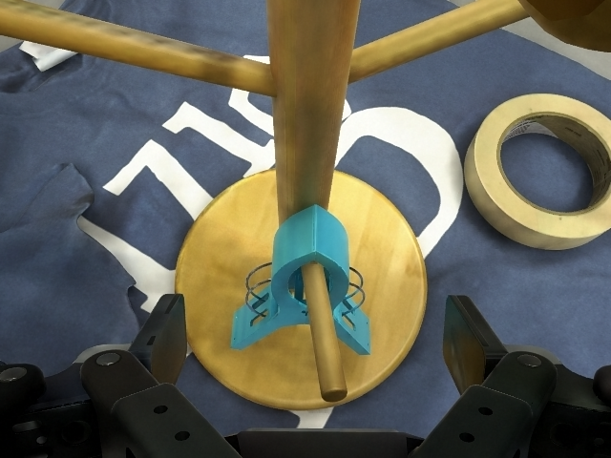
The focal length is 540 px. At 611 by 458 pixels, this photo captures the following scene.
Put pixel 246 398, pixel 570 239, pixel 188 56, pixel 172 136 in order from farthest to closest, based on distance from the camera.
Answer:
pixel 172 136
pixel 570 239
pixel 246 398
pixel 188 56

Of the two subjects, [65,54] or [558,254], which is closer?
[558,254]

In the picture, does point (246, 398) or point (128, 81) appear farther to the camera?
point (128, 81)

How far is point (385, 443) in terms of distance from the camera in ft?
0.32

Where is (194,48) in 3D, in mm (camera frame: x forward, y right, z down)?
(143, -29, -48)

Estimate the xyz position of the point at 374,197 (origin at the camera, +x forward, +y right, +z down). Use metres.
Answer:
(0.370, 0.047, -0.022)

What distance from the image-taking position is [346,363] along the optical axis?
12.93 inches

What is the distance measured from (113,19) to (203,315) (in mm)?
267

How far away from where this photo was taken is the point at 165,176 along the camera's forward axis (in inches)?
15.30

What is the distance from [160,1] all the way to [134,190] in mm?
175

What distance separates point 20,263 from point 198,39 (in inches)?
8.61

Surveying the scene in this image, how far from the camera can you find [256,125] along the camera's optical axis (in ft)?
1.33

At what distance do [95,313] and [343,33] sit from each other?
0.834ft

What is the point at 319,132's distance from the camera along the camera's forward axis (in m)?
0.17

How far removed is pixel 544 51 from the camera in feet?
1.43

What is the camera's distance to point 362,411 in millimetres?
331

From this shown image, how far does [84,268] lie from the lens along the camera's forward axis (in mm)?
339

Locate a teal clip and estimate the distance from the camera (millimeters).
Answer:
(296, 239), 216 millimeters
